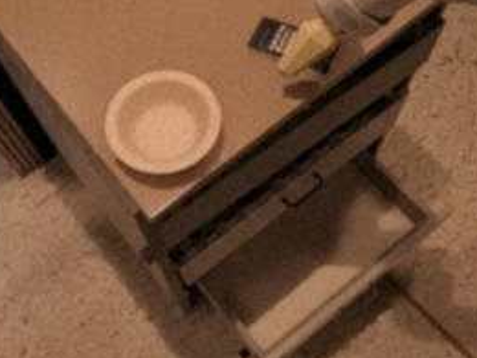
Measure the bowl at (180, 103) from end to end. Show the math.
True size: about 15.8 cm
Opposite edges: (105, 122), (219, 122)
Apparent size = 219 - 105 = 114 px
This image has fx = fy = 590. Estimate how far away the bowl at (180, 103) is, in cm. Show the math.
Distance from the camera = focal length * true size / apparent size = 590 * 15.8 / 114 = 81.8 cm
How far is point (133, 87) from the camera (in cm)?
82.7
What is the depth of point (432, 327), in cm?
152.5
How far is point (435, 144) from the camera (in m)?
1.74
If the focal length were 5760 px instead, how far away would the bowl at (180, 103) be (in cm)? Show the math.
Distance from the camera = focal length * true size / apparent size = 5760 * 15.8 / 114 = 798.3 cm
